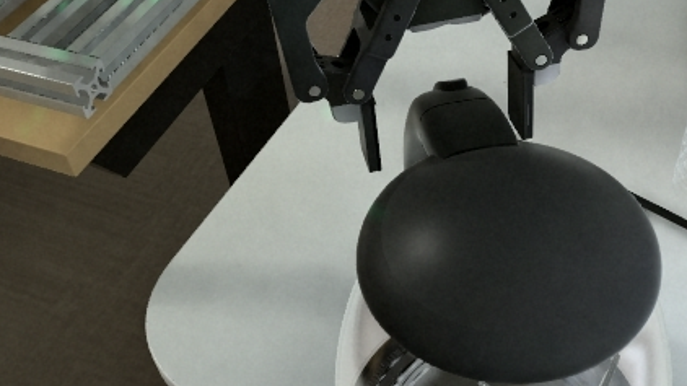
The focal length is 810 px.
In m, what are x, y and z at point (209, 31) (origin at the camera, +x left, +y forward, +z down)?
(0.143, 0.864, -0.173)

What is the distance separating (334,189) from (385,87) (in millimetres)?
124

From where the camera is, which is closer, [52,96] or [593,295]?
[593,295]

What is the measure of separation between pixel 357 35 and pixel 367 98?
29mm

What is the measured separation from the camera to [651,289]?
283 millimetres

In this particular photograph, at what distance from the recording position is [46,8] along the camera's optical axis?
778mm

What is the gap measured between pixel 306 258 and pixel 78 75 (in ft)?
0.925

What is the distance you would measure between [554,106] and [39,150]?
0.437 metres

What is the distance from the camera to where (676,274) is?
1.738ft

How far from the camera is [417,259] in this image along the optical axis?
28.8cm

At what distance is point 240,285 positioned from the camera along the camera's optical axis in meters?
0.558

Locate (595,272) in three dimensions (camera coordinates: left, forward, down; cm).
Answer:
(-8.6, 27.6, 2.7)

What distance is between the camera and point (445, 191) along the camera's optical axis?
30.1 centimetres

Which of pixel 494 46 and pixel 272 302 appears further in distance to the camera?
pixel 494 46

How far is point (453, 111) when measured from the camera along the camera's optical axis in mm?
346

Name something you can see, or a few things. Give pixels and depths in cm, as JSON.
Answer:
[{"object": "glass electric kettle", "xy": [451, 324], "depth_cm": 27.5}]

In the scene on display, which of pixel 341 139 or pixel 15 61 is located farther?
pixel 15 61

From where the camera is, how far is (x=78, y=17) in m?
0.777
